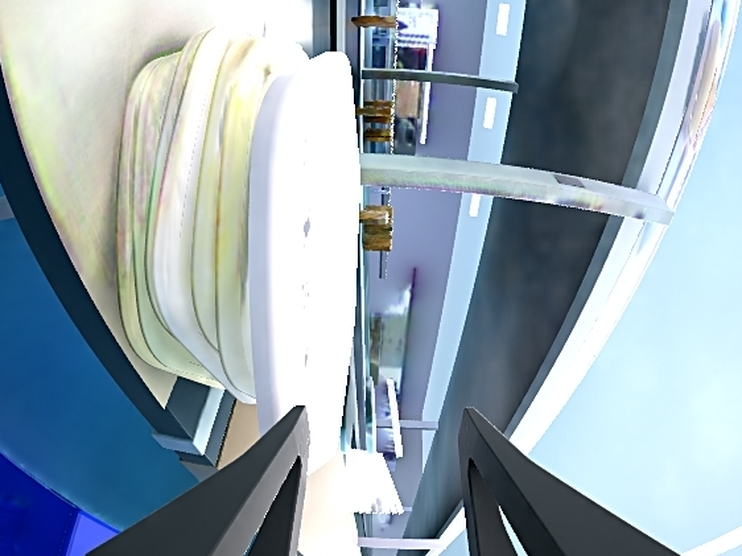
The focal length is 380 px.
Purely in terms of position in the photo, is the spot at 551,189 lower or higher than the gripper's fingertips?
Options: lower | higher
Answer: higher
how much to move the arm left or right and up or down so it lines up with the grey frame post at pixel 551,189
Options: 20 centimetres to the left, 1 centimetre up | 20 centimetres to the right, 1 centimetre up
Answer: 20 centimetres to the right, 1 centimetre up
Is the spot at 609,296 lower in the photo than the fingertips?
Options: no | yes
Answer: no
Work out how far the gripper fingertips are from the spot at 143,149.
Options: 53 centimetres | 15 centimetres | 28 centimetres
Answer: 15 centimetres
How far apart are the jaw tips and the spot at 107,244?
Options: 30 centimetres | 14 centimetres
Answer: 14 centimetres
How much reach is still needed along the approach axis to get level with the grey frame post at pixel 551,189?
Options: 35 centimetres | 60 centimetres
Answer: 35 centimetres
